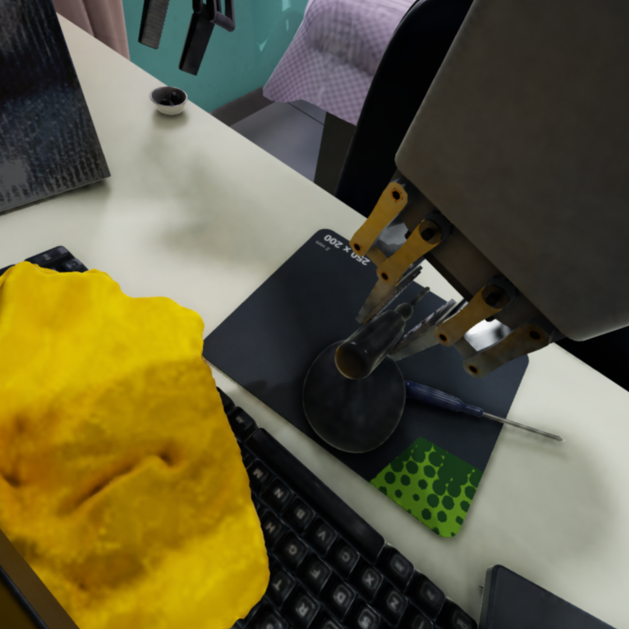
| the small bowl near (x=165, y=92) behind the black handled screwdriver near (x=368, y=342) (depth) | 289 mm |
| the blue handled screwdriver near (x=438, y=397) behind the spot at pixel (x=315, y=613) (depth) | 103 mm |
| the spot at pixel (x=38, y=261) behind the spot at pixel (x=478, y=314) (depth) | 164 mm |
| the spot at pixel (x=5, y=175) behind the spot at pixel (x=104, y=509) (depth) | 141 mm |
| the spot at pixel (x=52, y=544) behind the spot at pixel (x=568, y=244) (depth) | 86 mm |
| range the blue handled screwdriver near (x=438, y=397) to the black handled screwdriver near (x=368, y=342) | 145 mm |
